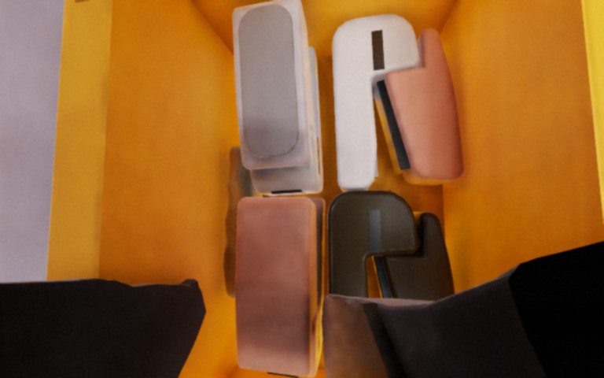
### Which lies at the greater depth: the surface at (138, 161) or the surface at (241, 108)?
Farther: the surface at (241, 108)

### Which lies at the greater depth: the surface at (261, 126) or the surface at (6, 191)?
Farther: the surface at (6, 191)

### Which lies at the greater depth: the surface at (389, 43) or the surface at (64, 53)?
Farther: the surface at (389, 43)

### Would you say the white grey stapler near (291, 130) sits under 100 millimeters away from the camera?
Yes.

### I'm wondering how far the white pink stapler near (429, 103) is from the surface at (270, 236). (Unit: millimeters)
73 millimeters or so.

